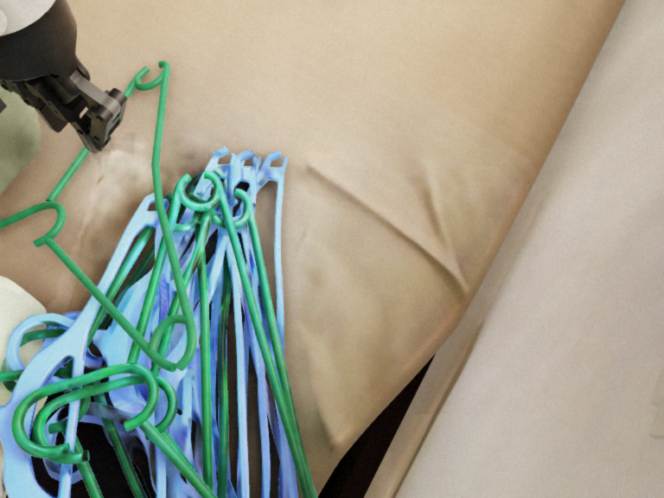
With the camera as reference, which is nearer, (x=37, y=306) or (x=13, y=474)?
(x=13, y=474)

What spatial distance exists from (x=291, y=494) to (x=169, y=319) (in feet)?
0.600

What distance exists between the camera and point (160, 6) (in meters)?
0.607

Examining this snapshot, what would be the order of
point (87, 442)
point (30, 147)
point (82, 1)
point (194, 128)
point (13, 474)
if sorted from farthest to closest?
point (82, 1) → point (194, 128) → point (30, 147) → point (87, 442) → point (13, 474)

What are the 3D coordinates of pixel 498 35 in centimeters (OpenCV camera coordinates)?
(21.5, -27.6, 65.6)

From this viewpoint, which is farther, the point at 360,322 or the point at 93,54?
the point at 93,54

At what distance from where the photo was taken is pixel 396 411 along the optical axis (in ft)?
1.972

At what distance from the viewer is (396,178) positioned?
1.889 ft

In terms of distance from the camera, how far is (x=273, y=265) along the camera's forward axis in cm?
52.3

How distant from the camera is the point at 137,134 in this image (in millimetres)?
548

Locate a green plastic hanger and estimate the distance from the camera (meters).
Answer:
(190, 347), 0.384 meters

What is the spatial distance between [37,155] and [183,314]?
0.274 meters

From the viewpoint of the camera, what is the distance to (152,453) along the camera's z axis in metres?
0.424

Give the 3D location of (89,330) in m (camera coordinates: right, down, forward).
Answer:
(-0.205, 0.069, 0.428)

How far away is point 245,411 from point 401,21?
50.0 centimetres

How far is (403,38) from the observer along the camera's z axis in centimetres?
63.4

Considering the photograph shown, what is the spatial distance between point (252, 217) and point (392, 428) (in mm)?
301

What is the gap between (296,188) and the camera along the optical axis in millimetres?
552
